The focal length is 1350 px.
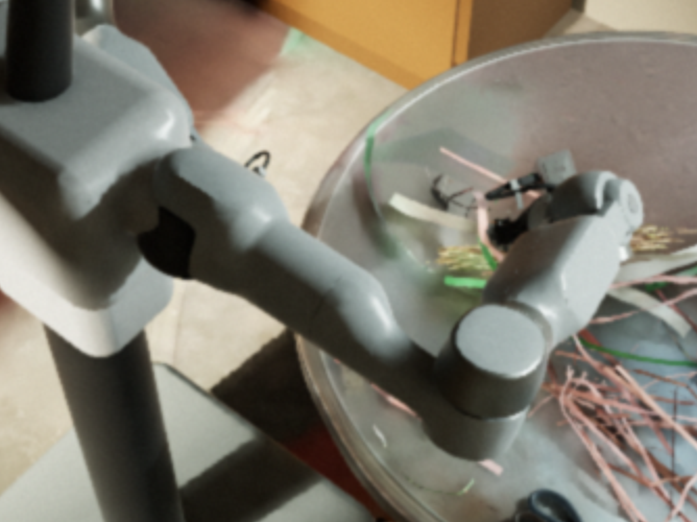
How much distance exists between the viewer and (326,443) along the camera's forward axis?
8.938 ft

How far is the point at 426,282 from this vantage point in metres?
1.974

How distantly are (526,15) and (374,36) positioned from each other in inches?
14.29

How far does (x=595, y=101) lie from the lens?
2.193 meters

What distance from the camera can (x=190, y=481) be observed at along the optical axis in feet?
7.769

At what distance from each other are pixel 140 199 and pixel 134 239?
0.093m

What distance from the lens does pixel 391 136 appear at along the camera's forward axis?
84.56 inches

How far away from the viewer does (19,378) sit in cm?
281.1

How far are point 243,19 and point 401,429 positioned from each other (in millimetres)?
1891

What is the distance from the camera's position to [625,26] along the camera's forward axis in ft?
11.227

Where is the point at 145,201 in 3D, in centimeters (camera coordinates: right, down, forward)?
(-20.5, -6.0, 134.7)

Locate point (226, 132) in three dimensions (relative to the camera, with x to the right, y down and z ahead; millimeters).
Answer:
(-294, -309, 3241)

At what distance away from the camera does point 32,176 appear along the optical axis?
1337mm

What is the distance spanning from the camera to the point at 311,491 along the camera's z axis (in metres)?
2.359

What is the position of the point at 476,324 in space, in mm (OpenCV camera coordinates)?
(114, 57, 1231)
